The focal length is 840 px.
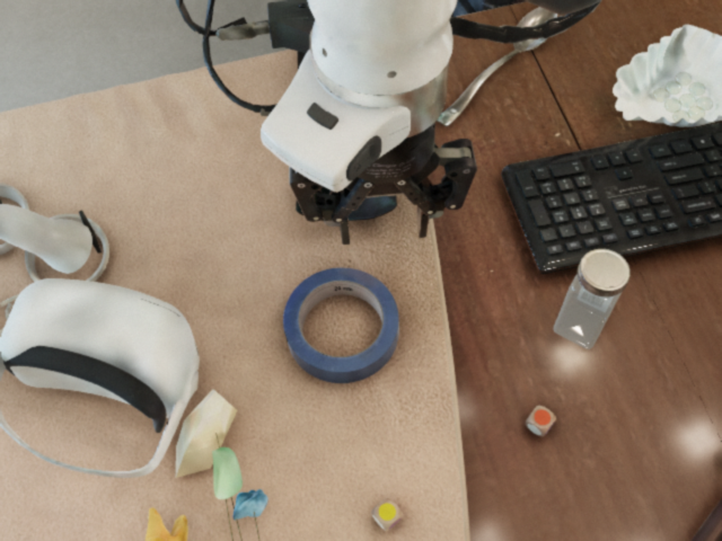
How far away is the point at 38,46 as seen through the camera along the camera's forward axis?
2.045 metres

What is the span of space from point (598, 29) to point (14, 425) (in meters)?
0.777

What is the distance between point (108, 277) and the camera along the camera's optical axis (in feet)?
2.790

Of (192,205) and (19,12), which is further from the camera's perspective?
(19,12)

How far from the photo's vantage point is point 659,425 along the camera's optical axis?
76.5 centimetres

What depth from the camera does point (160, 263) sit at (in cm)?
85.7

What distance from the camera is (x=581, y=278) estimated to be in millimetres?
723

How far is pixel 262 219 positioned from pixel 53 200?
0.228 meters

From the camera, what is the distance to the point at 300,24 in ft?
1.938

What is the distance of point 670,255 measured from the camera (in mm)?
850

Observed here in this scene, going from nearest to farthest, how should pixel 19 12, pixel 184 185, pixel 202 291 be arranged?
pixel 202 291, pixel 184 185, pixel 19 12

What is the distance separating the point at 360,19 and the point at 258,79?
54.0 cm

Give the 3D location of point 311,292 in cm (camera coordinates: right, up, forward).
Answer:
(-4.7, -2.1, 80.3)

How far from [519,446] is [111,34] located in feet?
5.494

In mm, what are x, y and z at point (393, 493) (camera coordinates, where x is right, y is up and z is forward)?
(28, -196, 736)

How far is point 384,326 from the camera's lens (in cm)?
78.4

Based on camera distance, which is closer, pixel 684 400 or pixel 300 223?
pixel 684 400
